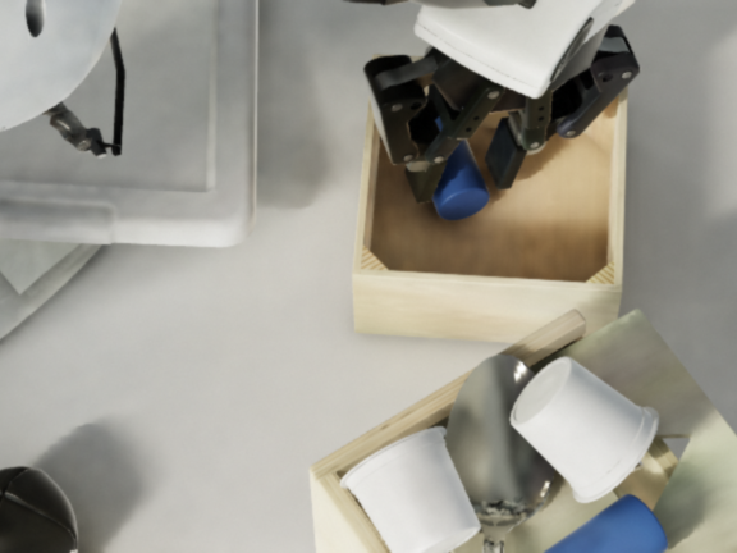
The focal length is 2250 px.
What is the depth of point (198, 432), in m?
1.128
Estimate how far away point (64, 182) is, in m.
1.133
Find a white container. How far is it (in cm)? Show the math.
Location: (403, 483)
Edges: (371, 519), (460, 479)
Size in pixels = √((460 - 371)² + (519 - 479)²) = 98 px
Physical size ≈ 4.1 cm
Depth = focal length × physical size / size in pixels = 2250 × 4.1 / 98 = 94.1 cm
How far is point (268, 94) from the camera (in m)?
1.225
